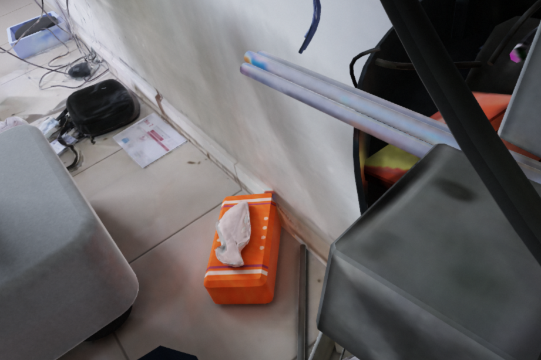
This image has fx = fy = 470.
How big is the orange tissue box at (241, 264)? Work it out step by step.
True span ≈ 22.7 cm
Opposite edges: (237, 303), (249, 194)
Apparent span = sqrt((249 - 237)^2 + (303 - 194)^2) = 110 px
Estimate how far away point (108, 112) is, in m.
1.385
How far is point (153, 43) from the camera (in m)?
1.122
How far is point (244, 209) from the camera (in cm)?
92.5
